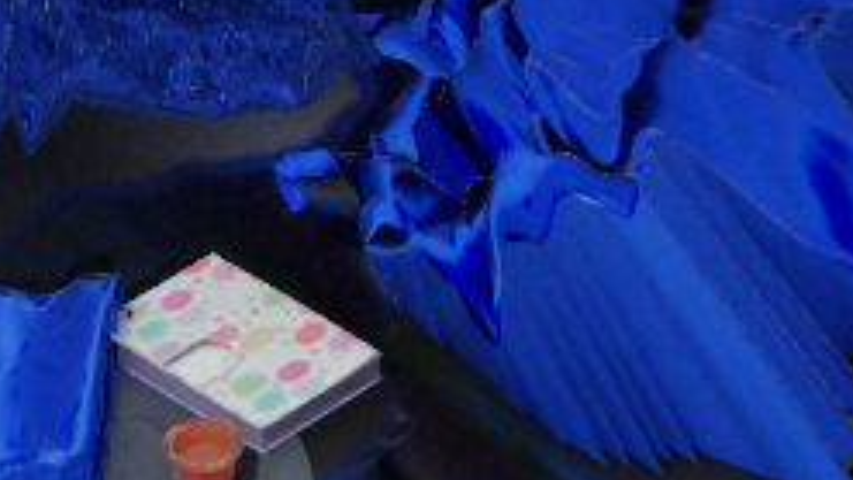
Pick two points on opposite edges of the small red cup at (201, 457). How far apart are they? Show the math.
Real span ≈ 4.7 cm
Edges: (176, 472), (241, 436)
Span in the image = √((241 - 176)² + (472 - 436)²) = 74 px
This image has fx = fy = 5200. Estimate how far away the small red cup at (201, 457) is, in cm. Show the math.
Depth = focal length × real span / span in the image = 5200 × 4.7 / 74 = 330.3 cm
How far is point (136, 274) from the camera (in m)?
3.345
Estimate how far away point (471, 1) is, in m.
3.481
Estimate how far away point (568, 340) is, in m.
3.223
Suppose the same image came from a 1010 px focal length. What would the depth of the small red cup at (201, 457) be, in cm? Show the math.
Depth = focal length × real span / span in the image = 1010 × 4.7 / 74 = 64.1 cm
